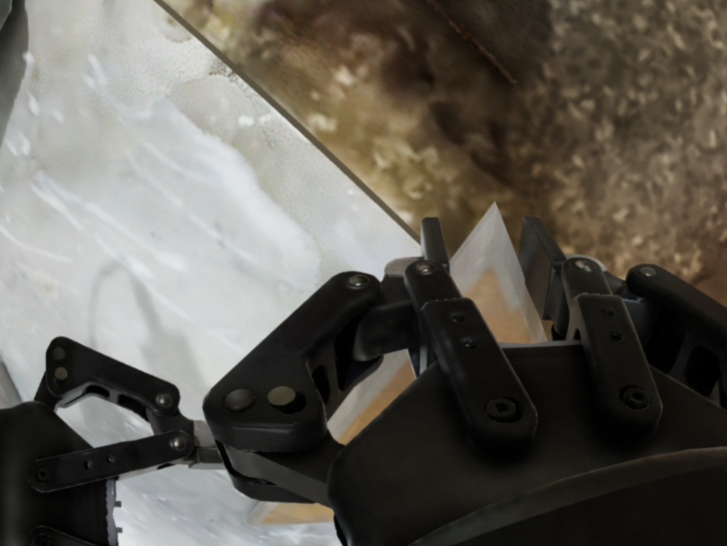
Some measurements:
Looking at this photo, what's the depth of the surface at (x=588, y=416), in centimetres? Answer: about 7.7 cm
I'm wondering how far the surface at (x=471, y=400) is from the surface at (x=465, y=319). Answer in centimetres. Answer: about 2.4 cm
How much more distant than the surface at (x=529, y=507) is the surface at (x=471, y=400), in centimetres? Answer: about 3.6 cm
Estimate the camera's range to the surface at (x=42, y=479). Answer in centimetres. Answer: about 13.2 cm
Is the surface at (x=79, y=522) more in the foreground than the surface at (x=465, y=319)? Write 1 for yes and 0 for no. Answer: 0
